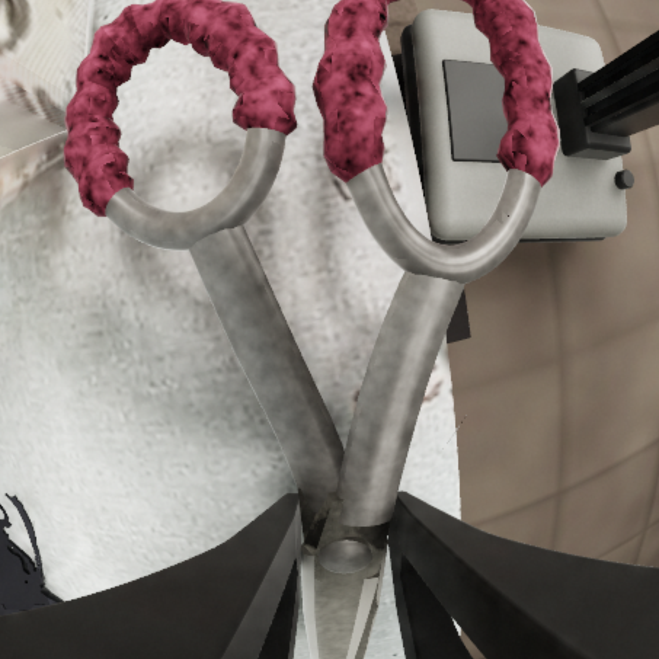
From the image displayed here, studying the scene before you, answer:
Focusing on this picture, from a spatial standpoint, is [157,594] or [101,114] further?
[101,114]

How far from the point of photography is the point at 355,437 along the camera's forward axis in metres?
0.07

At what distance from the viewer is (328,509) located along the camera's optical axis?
70 millimetres

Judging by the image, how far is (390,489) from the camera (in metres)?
0.07

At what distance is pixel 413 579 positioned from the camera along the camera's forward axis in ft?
0.21

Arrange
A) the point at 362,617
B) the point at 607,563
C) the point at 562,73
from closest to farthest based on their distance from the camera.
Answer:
the point at 607,563 < the point at 362,617 < the point at 562,73

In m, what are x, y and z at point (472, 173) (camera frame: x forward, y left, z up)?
(0.611, -0.253, 0.263)

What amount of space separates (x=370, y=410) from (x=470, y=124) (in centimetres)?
68.2

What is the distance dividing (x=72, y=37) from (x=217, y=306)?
0.286 ft

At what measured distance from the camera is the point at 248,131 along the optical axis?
55 mm

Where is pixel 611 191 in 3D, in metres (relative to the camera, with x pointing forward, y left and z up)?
(0.621, -0.587, 0.249)

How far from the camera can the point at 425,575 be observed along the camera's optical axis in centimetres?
5.0

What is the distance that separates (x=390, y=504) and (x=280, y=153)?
66 mm

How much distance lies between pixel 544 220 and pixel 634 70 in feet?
1.06

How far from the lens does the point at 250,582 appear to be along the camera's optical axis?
0.04m

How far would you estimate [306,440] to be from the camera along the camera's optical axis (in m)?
0.07

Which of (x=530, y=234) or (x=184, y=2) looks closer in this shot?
(x=184, y=2)

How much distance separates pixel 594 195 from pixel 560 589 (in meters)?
0.83

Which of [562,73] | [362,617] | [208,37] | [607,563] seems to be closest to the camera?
[607,563]

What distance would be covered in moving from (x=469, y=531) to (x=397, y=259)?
0.139 ft

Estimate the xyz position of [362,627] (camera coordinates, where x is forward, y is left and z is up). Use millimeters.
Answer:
(83, -9, -80)

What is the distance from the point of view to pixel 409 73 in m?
0.66
